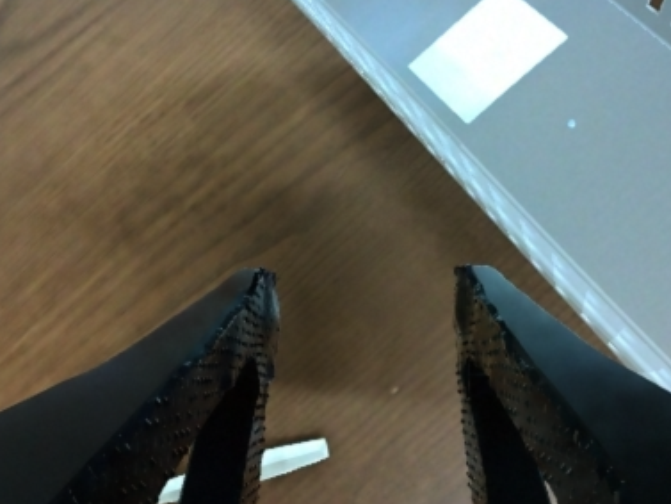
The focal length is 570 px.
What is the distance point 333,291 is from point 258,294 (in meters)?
0.176

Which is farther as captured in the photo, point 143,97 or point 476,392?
point 143,97

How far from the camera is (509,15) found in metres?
0.259

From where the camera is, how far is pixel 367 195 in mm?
265

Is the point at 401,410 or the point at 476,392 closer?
the point at 476,392

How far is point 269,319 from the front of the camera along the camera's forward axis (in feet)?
0.287

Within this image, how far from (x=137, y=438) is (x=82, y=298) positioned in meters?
0.282

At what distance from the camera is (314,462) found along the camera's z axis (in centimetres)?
23.4

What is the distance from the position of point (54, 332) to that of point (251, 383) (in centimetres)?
25.5

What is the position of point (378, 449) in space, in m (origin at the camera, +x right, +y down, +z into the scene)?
(0.018, 0.081, 0.234)

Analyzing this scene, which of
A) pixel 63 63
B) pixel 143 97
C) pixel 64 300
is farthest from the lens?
pixel 63 63

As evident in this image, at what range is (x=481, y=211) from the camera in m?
0.246

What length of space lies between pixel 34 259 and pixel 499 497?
309 mm

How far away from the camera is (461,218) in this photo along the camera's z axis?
0.248m

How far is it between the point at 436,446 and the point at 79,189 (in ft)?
0.767

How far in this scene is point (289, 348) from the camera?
10.16 inches

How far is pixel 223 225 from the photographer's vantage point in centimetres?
28.7

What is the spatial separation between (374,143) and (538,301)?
106 mm

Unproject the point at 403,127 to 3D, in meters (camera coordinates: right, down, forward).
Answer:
(0.032, -0.059, 0.268)

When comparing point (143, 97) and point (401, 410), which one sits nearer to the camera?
point (401, 410)

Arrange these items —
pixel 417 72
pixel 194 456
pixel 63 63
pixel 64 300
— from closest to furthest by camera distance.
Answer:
pixel 194 456 < pixel 417 72 < pixel 64 300 < pixel 63 63

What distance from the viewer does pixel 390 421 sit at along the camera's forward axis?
0.235 metres

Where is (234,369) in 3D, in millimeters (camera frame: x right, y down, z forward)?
(-12, 14, 69)
